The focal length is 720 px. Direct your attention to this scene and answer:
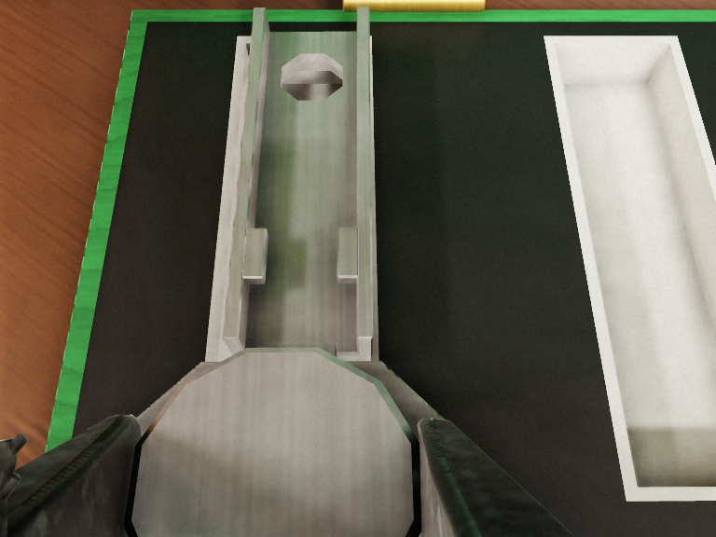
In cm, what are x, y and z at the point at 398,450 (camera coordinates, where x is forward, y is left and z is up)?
(7.9, -0.4, -2.0)

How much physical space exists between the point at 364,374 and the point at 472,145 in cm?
6.7

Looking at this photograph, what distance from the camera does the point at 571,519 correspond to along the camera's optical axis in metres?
0.105

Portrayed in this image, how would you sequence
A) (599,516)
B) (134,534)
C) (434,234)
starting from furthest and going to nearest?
(434,234)
(599,516)
(134,534)

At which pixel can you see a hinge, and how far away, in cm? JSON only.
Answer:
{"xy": [247, 417], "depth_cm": 8.0}

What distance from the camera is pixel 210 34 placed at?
150 millimetres

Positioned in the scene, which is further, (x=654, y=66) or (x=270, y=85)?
(x=654, y=66)

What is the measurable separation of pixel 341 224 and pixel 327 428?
48mm

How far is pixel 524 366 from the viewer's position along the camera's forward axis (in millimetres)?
116

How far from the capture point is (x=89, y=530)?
6.6cm

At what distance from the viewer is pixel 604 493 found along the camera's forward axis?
10.6 cm

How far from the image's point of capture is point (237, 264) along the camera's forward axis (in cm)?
11.0

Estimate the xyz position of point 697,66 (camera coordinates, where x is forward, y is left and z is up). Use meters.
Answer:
(0.146, -0.069, 0.041)

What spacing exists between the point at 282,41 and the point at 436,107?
0.033 metres

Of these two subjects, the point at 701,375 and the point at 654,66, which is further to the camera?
the point at 654,66

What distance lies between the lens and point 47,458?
0.222 feet

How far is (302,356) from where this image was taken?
0.084 m
